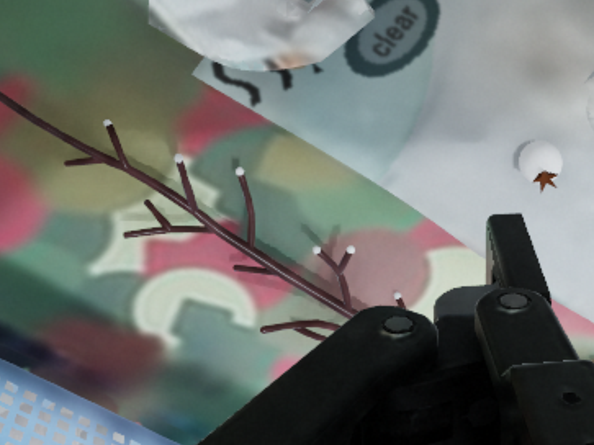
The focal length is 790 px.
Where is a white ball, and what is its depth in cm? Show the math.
Position in the image: (535, 157)
Endpoints: (525, 147), (556, 178)
Apparent span = √((556 - 525)² + (178 - 147)²) = 44 px
True span ≈ 1.3 cm
Distance from the camera = focal length × true span / apparent span = 790 × 1.3 / 44 = 23.3 cm
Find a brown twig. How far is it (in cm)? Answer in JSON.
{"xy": [216, 229], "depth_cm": 23.8}
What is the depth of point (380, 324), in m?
0.117
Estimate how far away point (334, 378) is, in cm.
10.4
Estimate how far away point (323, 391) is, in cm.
10.1
